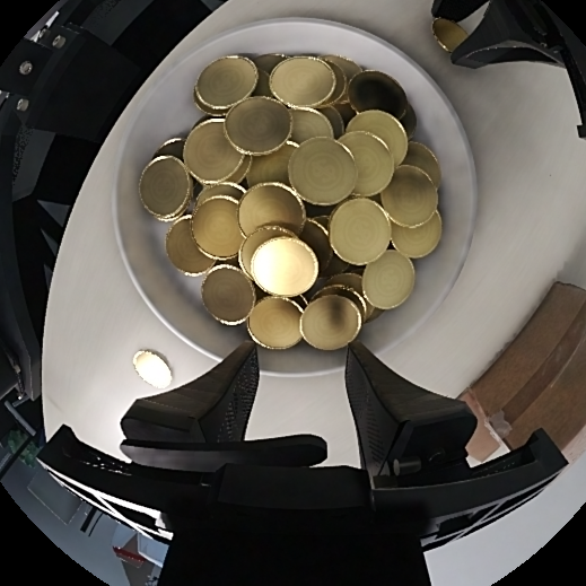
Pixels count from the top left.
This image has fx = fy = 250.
Comparing the light grey plate seen at x=139, y=238 with the surface at x=388, y=92, the nearer to the camera is the surface at x=388, y=92.
Comparing the surface at x=481, y=94 with the surface at x=542, y=273, the nearer to the camera is the surface at x=481, y=94.
Comparing the gold coin seen at x=318, y=325 with the surface at x=137, y=57, the nearer to the camera is the gold coin seen at x=318, y=325.
The z-distance from the camera to the surface at x=412, y=180 is 11 centimetres.
From the gold coin seen at x=318, y=325 to the light grey plate seen at x=139, y=238 it is 11 centimetres.
